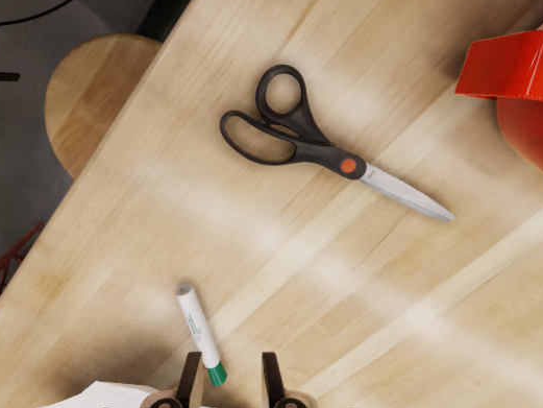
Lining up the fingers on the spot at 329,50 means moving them 2.7 inches right and 7.4 inches up.
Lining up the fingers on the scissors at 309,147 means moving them 2.2 inches right and 4.8 inches up.
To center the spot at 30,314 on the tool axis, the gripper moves 8.5 inches left and 1.5 inches down.
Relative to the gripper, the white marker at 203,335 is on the left.
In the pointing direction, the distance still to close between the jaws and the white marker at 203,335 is 5.3 inches.
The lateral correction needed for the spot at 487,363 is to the right.
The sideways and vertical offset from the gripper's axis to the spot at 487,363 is 9.9 inches right and 3.2 inches down.
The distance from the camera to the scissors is 8.3 inches.
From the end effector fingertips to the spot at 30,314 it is 10.7 inches.
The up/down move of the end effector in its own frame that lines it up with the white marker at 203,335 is 1.8 inches down.
